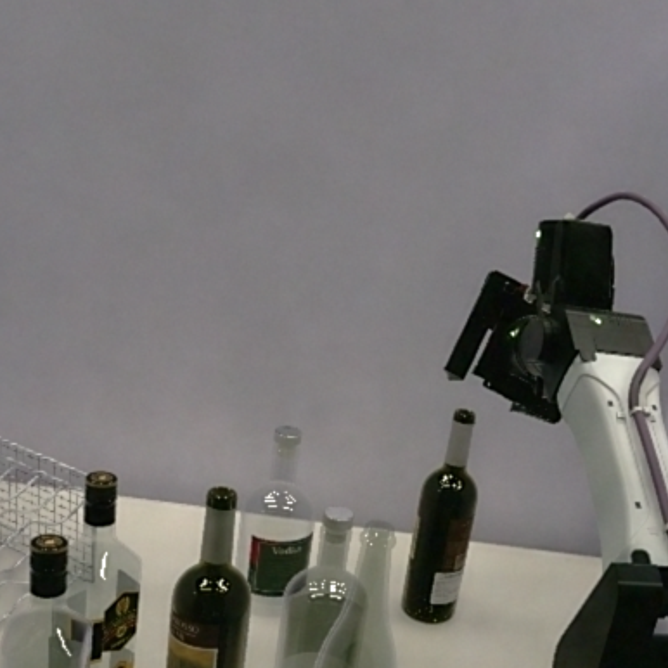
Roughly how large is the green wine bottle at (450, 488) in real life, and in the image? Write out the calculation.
Actual size ≈ 29.1 cm
Opposite edges: (424, 622), (466, 408)
Size in pixels = √((466 − 424)² + (622 − 408)²) = 218 px
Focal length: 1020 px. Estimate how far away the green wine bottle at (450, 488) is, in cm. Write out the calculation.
Depth = focal length × actual size ÷ size in pixels = 1020 × 29.1 ÷ 218 = 136.2 cm
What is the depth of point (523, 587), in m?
1.492
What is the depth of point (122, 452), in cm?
150.0
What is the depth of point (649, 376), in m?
0.717
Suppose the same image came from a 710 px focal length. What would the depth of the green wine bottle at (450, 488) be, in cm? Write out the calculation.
Depth = focal length × actual size ÷ size in pixels = 710 × 29.1 ÷ 218 = 94.8 cm
